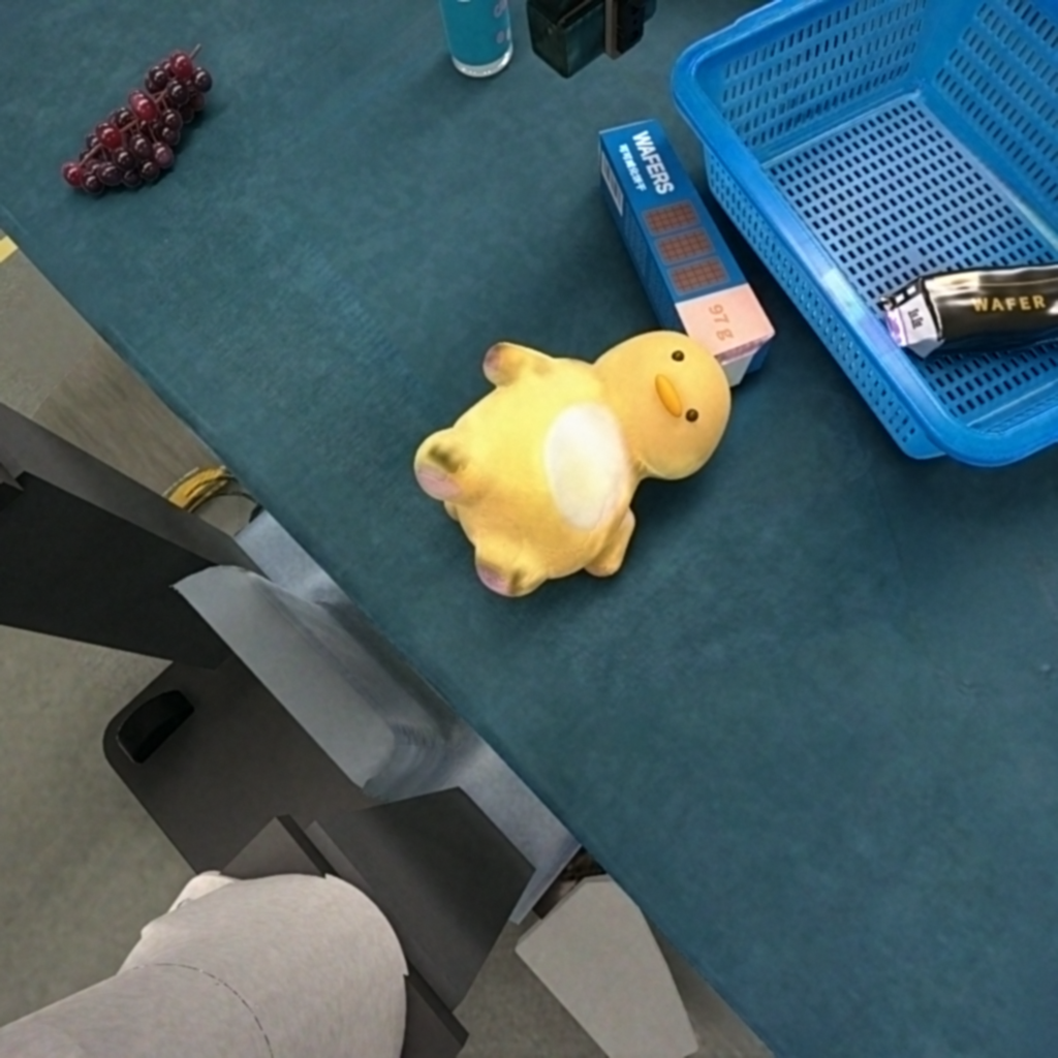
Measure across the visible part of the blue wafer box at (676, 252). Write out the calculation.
Real span ~ 6.7 cm
Edge pixels: (638, 274), (717, 230)
Apparent span = sqrt((717 - 638)**2 + (274 - 230)**2) = 90 px
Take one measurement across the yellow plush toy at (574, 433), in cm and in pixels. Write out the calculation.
Real span ~ 17.7 cm
Edge pixels: (475, 555), (658, 331)
Apparent span = sqrt((658 - 475)**2 + (555 - 331)**2) = 289 px
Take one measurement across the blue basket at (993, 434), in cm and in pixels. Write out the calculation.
Real span ~ 28.4 cm
Edge pixels: (864, 11), (864, 398)
Apparent span = 398 - 11 = 387 px
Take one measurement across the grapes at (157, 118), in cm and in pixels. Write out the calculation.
Real span ~ 14.6 cm
Edge pixels: (88, 192), (205, 69)
Apparent span = sqrt((205 - 88)**2 + (192 - 69)**2) = 170 px
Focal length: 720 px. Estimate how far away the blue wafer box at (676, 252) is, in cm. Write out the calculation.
Distance = focal length * real span / apparent span = 720 * 6.7 / 90 = 53.6 cm
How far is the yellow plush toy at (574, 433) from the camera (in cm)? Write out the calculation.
Distance = focal length * real span / apparent span = 720 * 17.7 / 289 = 44.1 cm
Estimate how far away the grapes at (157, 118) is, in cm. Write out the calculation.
Distance = focal length * real span / apparent span = 720 * 14.6 / 170 = 61.8 cm
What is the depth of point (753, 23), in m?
0.491
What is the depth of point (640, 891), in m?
0.435
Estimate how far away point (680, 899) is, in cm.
43.2
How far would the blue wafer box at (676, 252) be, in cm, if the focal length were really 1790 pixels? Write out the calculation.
Distance = focal length * real span / apparent span = 1790 * 6.7 / 90 = 133.3 cm
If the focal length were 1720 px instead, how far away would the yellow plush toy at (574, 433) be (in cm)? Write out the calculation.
Distance = focal length * real span / apparent span = 1720 * 17.7 / 289 = 105.3 cm
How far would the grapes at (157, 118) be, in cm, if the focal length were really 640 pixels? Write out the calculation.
Distance = focal length * real span / apparent span = 640 * 14.6 / 170 = 55.0 cm
